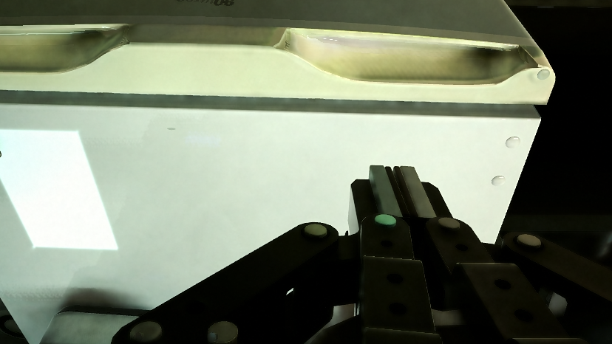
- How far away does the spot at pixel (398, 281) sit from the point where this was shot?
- Roughly 96 millimetres from the viewpoint.
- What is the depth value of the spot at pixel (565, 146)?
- I'd say 1211 millimetres.
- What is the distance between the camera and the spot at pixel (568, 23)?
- About 1105 millimetres.
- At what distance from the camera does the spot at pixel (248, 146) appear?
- That's 375 millimetres.
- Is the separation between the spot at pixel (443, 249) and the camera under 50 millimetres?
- no
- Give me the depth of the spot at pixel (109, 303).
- I'd say 508 millimetres.
